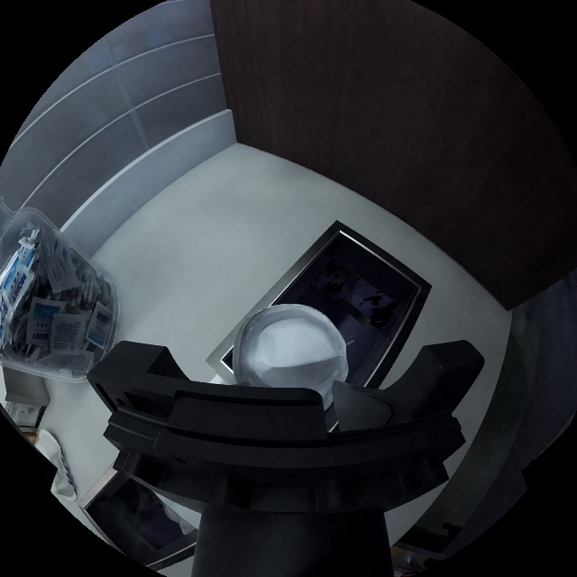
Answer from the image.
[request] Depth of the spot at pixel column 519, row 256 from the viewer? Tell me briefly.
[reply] 187 mm from the camera.
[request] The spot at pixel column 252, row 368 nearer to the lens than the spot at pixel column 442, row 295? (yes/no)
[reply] Yes.
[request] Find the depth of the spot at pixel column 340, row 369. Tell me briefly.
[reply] Somewhere near 145 mm.
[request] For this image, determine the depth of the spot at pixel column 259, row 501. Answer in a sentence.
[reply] It's 27 mm away.
